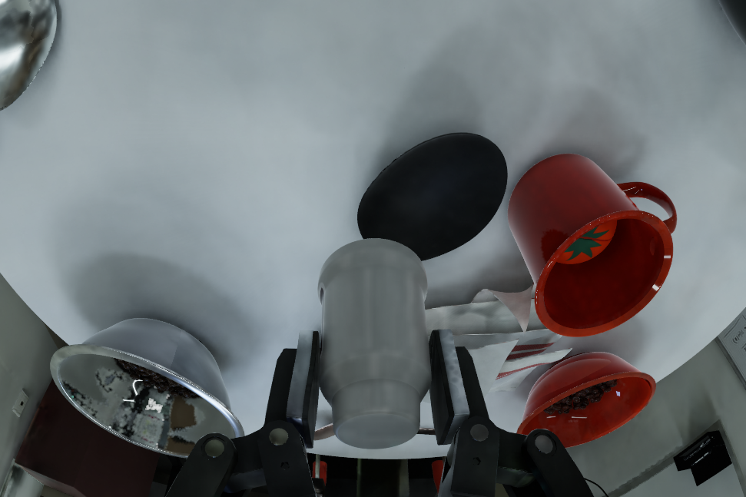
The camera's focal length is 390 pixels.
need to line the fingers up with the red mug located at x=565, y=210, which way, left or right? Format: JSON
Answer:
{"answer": "right"}
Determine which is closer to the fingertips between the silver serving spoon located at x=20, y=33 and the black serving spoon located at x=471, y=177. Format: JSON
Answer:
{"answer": "black serving spoon"}
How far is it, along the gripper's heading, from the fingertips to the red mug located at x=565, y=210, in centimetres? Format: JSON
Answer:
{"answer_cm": 7.0}
